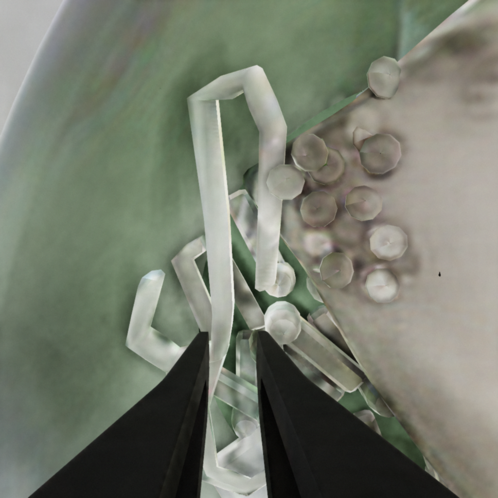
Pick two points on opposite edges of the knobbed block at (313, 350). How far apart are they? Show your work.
True span ≈ 4.8 cm
Edges: (267, 308), (356, 389)
Span in pixels = sqrt((356 - 267)^2 + (389 - 308)^2) = 120 px
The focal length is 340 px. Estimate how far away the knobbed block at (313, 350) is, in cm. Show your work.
Distance = focal length * true span / span in pixels = 340 * 4.8 / 120 = 13.6 cm
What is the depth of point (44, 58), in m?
0.066
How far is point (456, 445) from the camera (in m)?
0.102
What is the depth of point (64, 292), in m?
0.098
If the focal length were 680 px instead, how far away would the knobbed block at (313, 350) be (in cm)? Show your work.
Distance = focal length * true span / span in pixels = 680 * 4.8 / 120 = 27.2 cm
